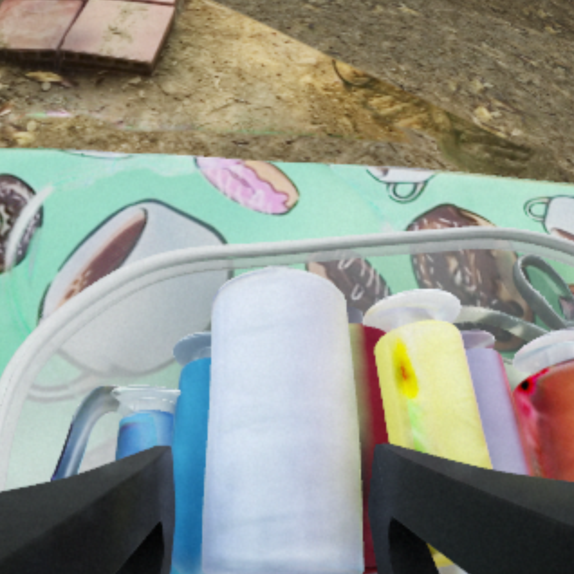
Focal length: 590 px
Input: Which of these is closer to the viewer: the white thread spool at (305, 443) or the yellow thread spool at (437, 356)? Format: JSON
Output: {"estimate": "white thread spool"}
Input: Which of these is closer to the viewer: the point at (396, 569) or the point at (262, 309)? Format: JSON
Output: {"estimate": "point at (396, 569)"}
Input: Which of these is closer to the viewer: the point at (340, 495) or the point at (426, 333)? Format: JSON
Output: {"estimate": "point at (340, 495)"}
